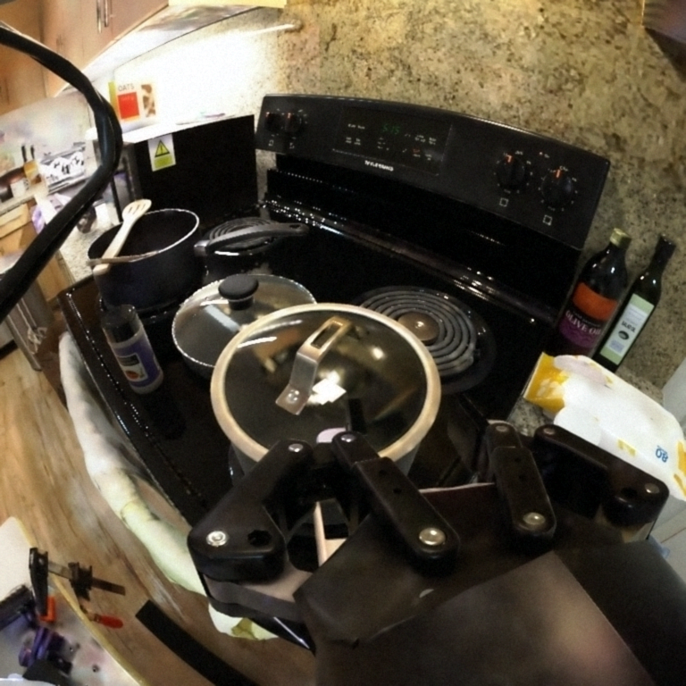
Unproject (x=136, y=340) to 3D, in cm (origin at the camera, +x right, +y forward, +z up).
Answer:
(-23.3, 35.5, 0.3)

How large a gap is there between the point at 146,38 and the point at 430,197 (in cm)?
113.8

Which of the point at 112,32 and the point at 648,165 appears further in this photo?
the point at 112,32

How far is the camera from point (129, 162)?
0.59 m

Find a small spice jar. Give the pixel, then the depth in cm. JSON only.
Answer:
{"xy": [142, 354], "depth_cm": 37.0}

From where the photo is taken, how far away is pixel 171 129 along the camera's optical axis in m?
0.67

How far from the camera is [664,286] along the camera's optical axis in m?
0.43

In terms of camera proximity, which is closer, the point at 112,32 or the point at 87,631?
the point at 87,631

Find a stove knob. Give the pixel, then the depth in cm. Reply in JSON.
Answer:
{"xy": [514, 166], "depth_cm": 43.3}

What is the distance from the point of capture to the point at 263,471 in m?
0.10

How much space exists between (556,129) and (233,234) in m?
0.55

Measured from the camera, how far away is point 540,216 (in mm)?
447

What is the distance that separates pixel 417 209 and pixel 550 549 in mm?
646

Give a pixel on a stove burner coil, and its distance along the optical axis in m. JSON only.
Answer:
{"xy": [426, 311], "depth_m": 0.528}

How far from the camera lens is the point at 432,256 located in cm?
64.2

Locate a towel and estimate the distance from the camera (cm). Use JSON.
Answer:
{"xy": [120, 492], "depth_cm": 35.2}

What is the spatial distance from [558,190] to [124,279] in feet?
2.10

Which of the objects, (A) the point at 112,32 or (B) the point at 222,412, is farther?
(A) the point at 112,32

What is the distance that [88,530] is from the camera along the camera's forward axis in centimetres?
99.2

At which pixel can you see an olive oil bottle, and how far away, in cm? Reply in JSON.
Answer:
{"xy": [609, 288], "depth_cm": 41.1}

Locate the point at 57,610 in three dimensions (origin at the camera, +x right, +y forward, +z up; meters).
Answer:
(-0.387, 0.271, -0.362)

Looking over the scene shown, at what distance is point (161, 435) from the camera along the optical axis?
0.36 metres
